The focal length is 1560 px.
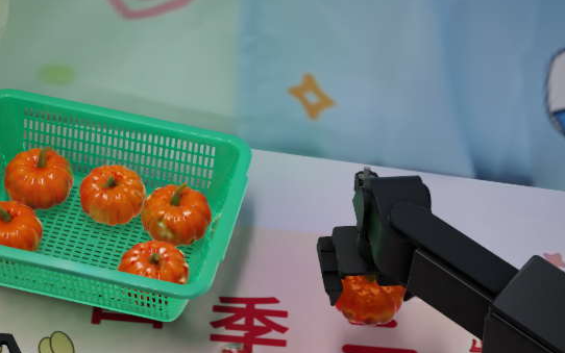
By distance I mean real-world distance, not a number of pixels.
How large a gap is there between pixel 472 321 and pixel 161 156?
1.812ft

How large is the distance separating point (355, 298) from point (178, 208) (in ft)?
0.931

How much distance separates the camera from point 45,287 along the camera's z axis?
1.880 metres

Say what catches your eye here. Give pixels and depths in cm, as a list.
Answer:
- green plastic basket (213,250): 183.1 cm
- orange pumpkin (47,169): 196.4 cm

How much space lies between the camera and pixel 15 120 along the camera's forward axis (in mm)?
1998

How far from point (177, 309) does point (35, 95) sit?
0.346 meters

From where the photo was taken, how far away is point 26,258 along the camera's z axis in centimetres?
180.1

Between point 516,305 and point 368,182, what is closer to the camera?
point 516,305

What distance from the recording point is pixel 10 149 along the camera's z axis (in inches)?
79.37

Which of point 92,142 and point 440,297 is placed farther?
point 92,142

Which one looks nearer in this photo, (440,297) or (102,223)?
(440,297)

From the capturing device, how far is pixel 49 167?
1.966 m

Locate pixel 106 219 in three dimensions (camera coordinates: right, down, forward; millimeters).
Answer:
(-219, 53, 1951)

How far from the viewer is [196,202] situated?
194.6 cm

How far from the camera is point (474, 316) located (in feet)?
5.206

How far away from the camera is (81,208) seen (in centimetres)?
199.5

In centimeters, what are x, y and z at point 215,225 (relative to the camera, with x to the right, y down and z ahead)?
(-8.1, 5.9, 189.4)

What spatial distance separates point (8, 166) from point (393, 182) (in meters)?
0.554
